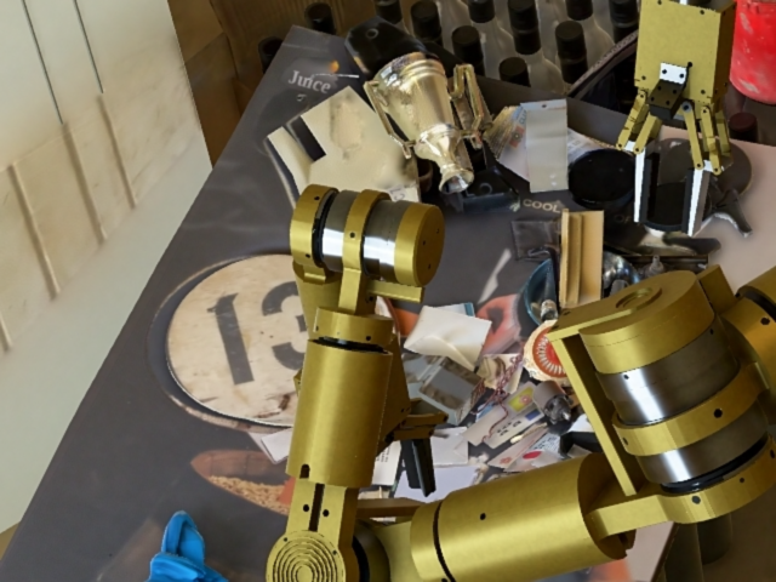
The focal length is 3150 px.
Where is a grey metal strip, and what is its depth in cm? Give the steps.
Pixel: (542, 114)
Edges: (526, 147), (567, 143)
Apparent size = √((567 − 526)² + (147 − 143)²) = 41 px
Real size ≈ 4.2 cm
Distance = focal length × real size ÷ apparent size = 3150 × 4.2 ÷ 41 = 322.7 cm
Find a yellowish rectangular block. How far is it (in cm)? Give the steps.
Pixel: (582, 254)
Edges: (560, 262), (602, 263)
Apparent size = √((602 − 560)² + (263 − 262)²) = 42 px
Real size ≈ 4.2 cm
Distance = focal length × real size ÷ apparent size = 3150 × 4.2 ÷ 42 = 315.0 cm
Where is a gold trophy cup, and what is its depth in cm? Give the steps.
Pixel: (435, 138)
Edges: (406, 54), (471, 184)
Apparent size = √((471 − 406)² + (184 − 54)²) = 145 px
Real size ≈ 14.8 cm
Distance = focal length × real size ÷ apparent size = 3150 × 14.8 ÷ 145 = 321.5 cm
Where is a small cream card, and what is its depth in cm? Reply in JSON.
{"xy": [495, 369], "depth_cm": 305.8}
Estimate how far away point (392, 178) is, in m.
3.167
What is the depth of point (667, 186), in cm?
316.6
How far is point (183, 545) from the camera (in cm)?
291.2
